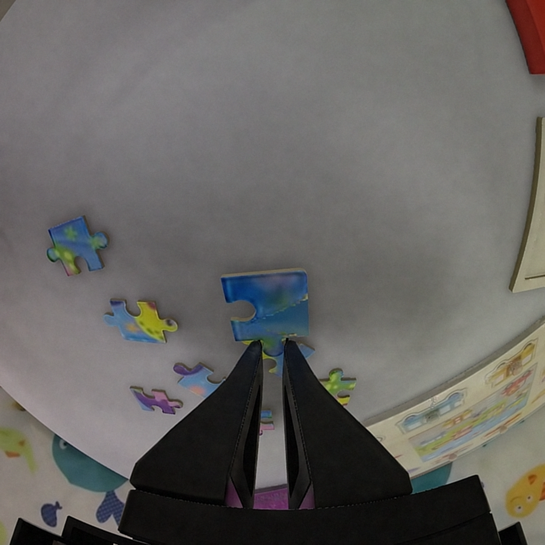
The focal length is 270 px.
- From where this photo was taken, how far away is the spot at [258, 401]?
- Approximately 94 mm.
- Camera-to-spot at [245, 535] range?
- Approximately 28 mm.
- depth from camera for the spot at [263, 290]
- Approximately 96 mm.
- Between the spot at [68, 270] and the spot at [265, 313], which is further from where the shot was taken?
- The spot at [68, 270].
- camera to the spot at [246, 413] distance pls
- Approximately 61 mm.
- Estimate the distance from the camera to the spot at [539, 204].
- Approximately 98 mm.
- How far apart, point to point, are the spot at [265, 313] and the spot at [258, 401]?
- Approximately 33 mm.
